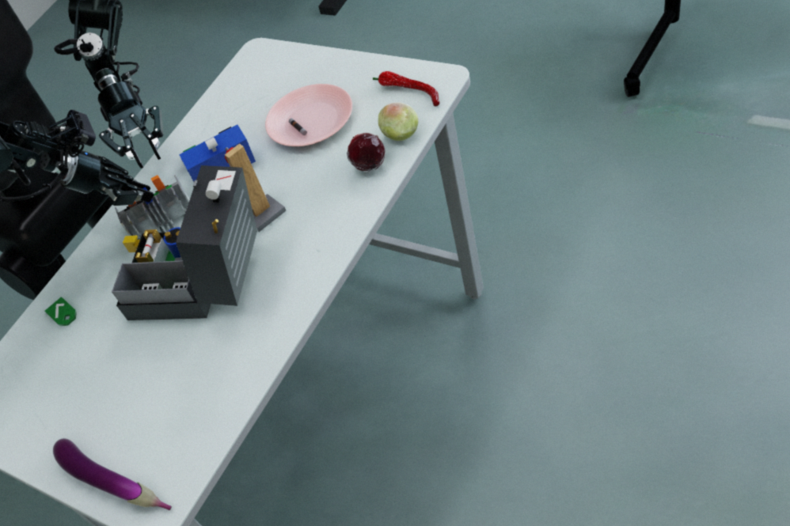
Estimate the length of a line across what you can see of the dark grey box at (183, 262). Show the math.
Physical span ≈ 29.6 cm
Edge pixels: (171, 319), (206, 165)
Span in the image = sqrt((206 - 171)^2 + (319 - 165)^2) = 158 px
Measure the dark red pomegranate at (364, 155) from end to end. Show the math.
Physical span ≈ 7.4 cm
Edge pixels: (360, 170), (372, 133)
Span in the image = sqrt((372 - 360)^2 + (170 - 133)^2) = 39 px
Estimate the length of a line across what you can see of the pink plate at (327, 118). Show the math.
Physical span ≈ 19.4 cm
Edge pixels: (266, 129), (352, 100)
Span in the image = sqrt((352 - 266)^2 + (129 - 100)^2) = 91 px
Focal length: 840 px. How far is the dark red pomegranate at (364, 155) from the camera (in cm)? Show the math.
Distance from the camera = focal length * physical span / span in the image = 840 * 7.4 / 39 = 159.4 cm
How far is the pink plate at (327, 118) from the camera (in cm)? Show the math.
Distance from the camera = focal length * physical span / span in the image = 840 * 19.4 / 91 = 179.1 cm
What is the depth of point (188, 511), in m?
1.355
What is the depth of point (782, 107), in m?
2.470
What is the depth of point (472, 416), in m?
2.156
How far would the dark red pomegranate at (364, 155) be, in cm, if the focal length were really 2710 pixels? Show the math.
Distance from the camera = focal length * physical span / span in the image = 2710 * 7.4 / 39 = 514.2 cm
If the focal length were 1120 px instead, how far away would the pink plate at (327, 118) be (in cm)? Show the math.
Distance from the camera = focal length * physical span / span in the image = 1120 * 19.4 / 91 = 238.8 cm
